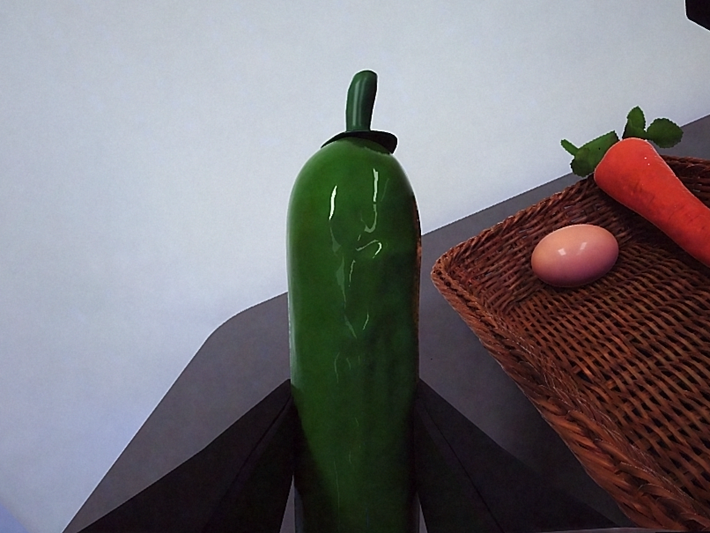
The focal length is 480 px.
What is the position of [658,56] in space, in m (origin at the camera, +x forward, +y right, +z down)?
(0.519, 0.329, -0.228)

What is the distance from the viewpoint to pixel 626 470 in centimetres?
15.6

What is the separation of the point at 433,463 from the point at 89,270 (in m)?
0.779

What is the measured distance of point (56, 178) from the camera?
0.689m

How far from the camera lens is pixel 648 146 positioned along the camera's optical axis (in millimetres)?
332

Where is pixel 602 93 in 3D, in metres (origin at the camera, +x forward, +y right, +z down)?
(0.542, 0.279, -0.195)

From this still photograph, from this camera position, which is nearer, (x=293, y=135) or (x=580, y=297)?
(x=580, y=297)

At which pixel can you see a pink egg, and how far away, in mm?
[550,260], 335 mm

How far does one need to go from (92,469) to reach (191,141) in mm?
685

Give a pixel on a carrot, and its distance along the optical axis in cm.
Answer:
(689, 225), 28.7 cm

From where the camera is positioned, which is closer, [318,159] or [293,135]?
[318,159]

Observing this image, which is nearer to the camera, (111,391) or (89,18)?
(89,18)

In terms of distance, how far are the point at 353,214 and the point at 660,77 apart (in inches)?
22.74

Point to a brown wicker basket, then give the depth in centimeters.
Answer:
(610, 467), 16.2 centimeters

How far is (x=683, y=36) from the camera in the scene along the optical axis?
508 mm

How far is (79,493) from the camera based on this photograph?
3.172 feet

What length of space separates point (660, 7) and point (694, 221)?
34.6 cm

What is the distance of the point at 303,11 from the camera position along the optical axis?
0.554 meters

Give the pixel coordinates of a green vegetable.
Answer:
(343, 381)

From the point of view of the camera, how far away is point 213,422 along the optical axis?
463 millimetres

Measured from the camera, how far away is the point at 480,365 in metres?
0.346
